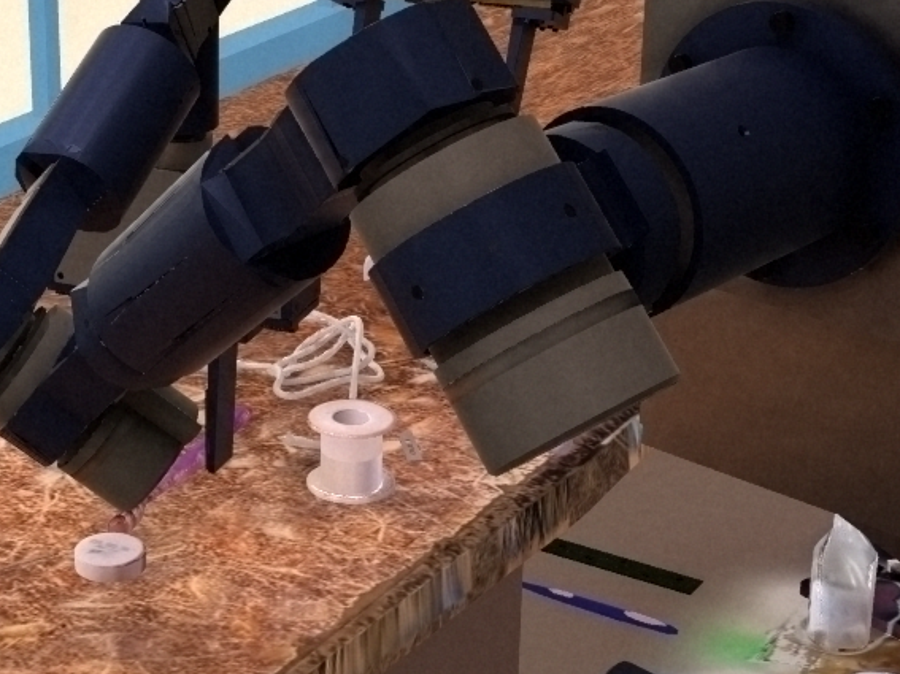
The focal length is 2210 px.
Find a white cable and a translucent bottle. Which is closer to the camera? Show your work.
White cable: at (356, 325), depth ~ 140.8 cm
Translucent bottle: at (840, 592), depth ~ 169.6 cm
Compare the depths: 140.8 < 169.6
Answer: white cable
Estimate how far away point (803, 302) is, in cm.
90.4
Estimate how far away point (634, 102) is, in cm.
80.6
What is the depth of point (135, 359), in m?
0.93
